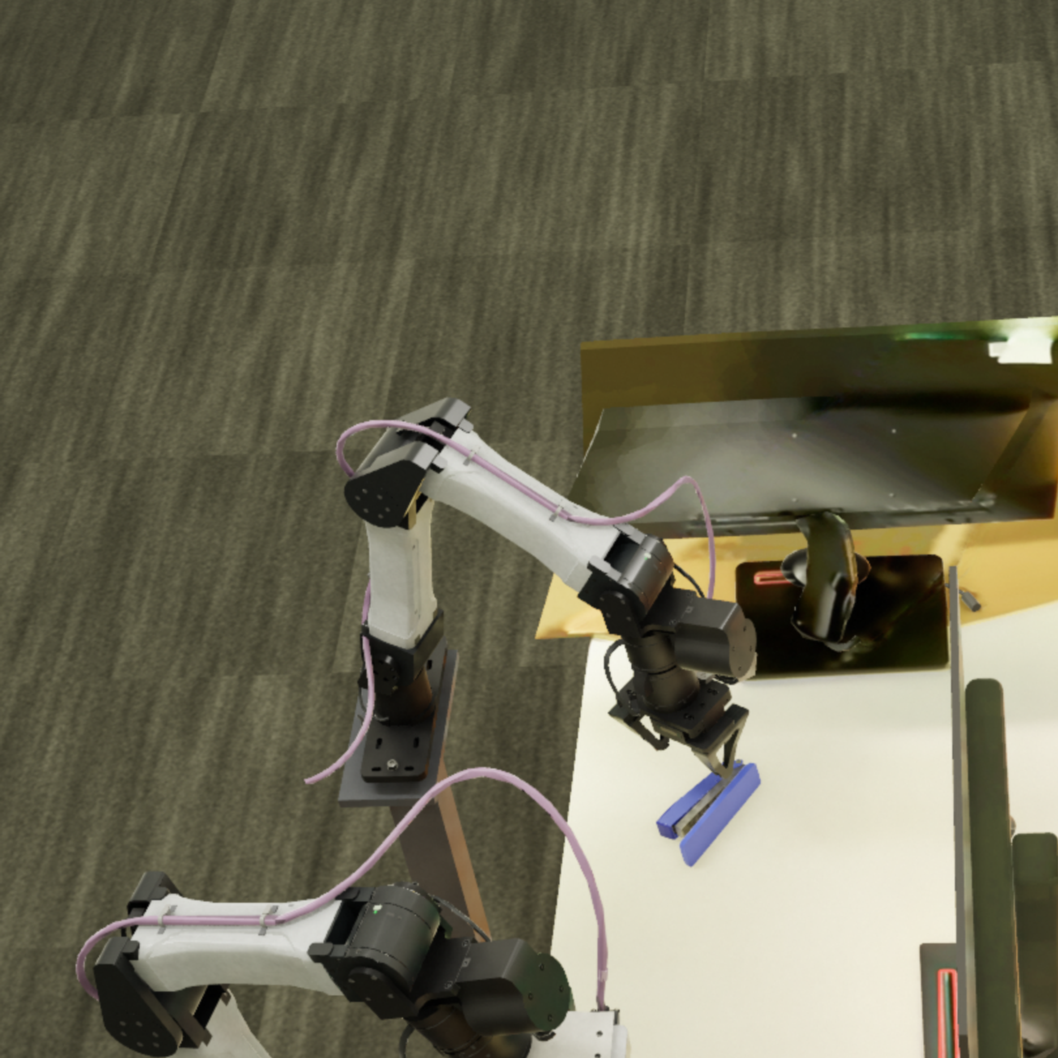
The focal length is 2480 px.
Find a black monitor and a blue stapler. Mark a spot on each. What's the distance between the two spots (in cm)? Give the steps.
Black monitor: pixel (985, 410), depth: about 247.2 cm
Blue stapler: pixel (689, 817), depth: about 252.7 cm
Offset across the image: about 50.6 cm
Depth offset = 252.7 - 247.2 = 5.5 cm
Straight-line distance = sqrt(offset across the image^2 + depth offset^2) = sqrt(50.6^2 + 5.5^2) = 50.9 cm
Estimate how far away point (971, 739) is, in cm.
219.9
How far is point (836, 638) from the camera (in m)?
2.624
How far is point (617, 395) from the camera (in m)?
2.516
